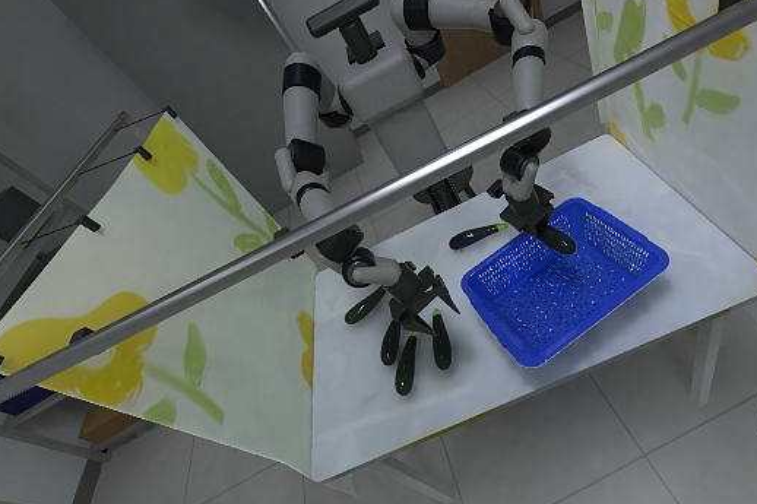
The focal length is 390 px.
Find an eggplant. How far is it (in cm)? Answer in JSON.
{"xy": [404, 374], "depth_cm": 89.1}
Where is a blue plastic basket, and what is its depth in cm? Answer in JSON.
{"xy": [484, 298], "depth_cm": 94.2}
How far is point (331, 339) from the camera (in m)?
1.101
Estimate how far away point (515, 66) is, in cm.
75.6
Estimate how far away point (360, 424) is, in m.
0.900
